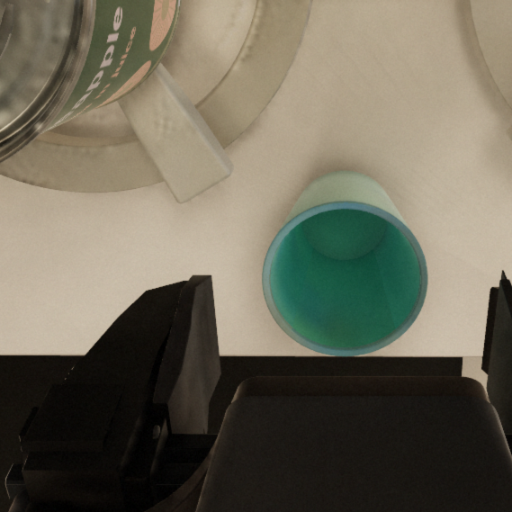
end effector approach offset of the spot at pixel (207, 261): 84 mm
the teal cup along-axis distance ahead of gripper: 64 mm
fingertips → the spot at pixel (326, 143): 91 mm
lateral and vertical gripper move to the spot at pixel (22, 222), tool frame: 100 mm left, 25 mm down
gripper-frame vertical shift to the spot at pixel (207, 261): 37 mm down
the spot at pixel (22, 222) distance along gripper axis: 87 mm
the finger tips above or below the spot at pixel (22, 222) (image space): below
